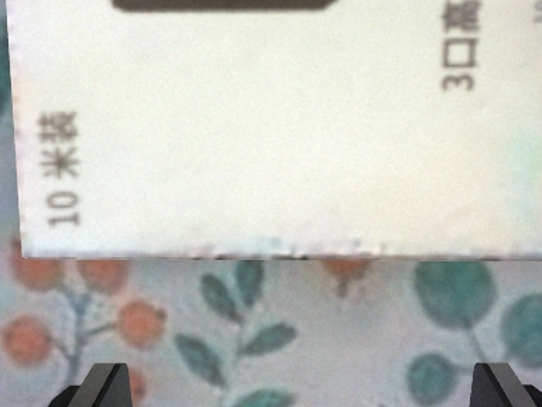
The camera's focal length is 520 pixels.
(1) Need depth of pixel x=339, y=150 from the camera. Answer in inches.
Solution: 6.0
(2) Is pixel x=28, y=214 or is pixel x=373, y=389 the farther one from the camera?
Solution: pixel x=373, y=389
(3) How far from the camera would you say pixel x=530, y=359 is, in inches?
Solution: 8.2
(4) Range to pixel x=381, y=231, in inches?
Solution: 6.1
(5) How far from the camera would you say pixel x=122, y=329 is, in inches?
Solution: 8.4
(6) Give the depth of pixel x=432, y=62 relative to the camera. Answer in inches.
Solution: 5.8
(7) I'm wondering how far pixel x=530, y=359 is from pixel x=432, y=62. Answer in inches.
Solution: 5.3
